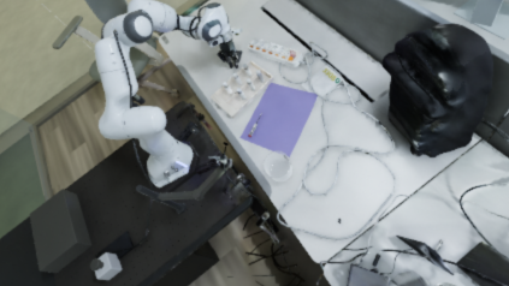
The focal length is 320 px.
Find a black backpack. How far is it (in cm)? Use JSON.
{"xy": [434, 73], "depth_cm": 89.4}
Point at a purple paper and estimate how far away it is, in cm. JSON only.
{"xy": [291, 108], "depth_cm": 146.3}
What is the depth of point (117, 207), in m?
1.462
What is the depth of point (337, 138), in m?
1.329
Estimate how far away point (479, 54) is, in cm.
84.7
